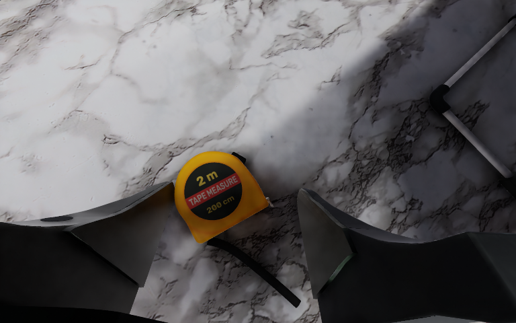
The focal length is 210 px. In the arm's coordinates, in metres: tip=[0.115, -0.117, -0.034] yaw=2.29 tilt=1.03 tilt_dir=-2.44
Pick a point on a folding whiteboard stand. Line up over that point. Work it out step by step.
Folding whiteboard stand: at (506, 179)
Going straight down, the gripper lands at: (238, 184)
Offset right in the image ≈ 0.232 m
Offset up in the image ≈ 0.019 m
Image right, in the arm's axes = (cos(yaw), sin(yaw)) = (cos(2.29), sin(2.29)) = (-0.659, 0.752)
Image up, in the arm's axes = (-sin(yaw), cos(yaw)) = (-0.752, -0.659)
Move = offset right · image right + offset up · image up = 0.232 · (-0.659, 0.752) + 0.019 · (-0.752, -0.659) = (-0.167, 0.162) m
Goal = tip + move = (0.115, -0.117) + (-0.167, 0.162) = (-0.052, 0.045) m
Distance to move = √((-0.167)² + 0.162²) = 0.233 m
Already lined up (within 0.02 m)? 0.233 ≥ 0.02, so no
